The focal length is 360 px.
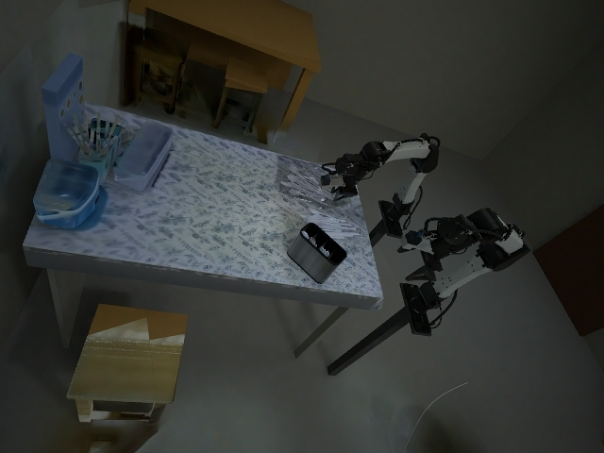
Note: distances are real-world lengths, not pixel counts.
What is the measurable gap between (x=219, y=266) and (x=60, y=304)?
0.58 metres

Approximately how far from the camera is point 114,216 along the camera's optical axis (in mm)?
1128

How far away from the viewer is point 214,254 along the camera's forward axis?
1186 millimetres

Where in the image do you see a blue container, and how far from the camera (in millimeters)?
(68, 219), 1016 millimeters

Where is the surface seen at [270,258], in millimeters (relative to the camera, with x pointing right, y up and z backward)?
(-111, -111, -1266)

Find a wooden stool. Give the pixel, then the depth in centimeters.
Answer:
[154, 346], 121.3 centimeters

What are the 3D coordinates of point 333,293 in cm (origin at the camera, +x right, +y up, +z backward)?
(11.4, -24.0, -129.6)

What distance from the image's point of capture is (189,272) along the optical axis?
3.685ft

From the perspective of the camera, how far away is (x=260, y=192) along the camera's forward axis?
145.0 centimetres

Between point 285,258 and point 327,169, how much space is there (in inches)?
13.67

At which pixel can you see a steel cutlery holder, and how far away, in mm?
(320,267), 1230 mm

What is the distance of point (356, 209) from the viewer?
1630 millimetres

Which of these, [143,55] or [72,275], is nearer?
[72,275]

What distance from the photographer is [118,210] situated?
1146 mm

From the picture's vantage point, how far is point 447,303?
2577mm

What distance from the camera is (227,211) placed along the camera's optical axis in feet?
4.34

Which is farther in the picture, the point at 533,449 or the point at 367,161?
the point at 533,449

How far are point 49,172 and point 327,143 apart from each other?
2.51 meters

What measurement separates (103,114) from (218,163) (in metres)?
0.47

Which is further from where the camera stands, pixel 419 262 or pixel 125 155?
pixel 419 262
